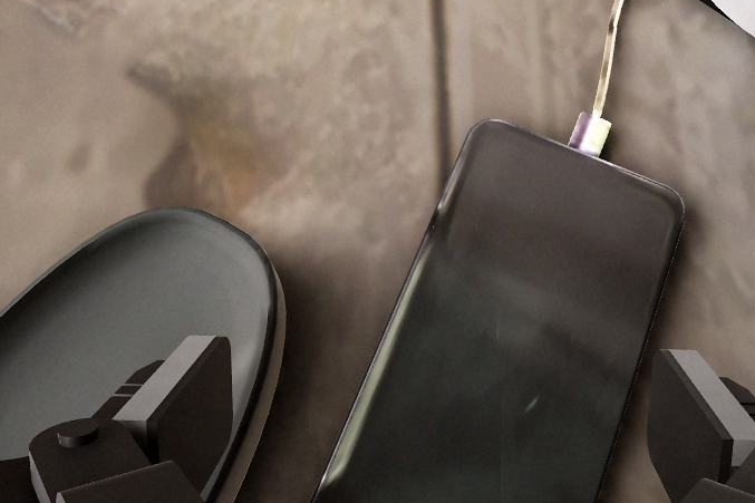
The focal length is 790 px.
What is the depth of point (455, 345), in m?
0.220
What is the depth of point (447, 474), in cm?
20.9
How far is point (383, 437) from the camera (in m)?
0.211
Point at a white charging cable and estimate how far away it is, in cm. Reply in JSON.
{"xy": [589, 124], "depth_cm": 24.7}
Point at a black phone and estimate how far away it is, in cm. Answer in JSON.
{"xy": [482, 297], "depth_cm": 22.5}
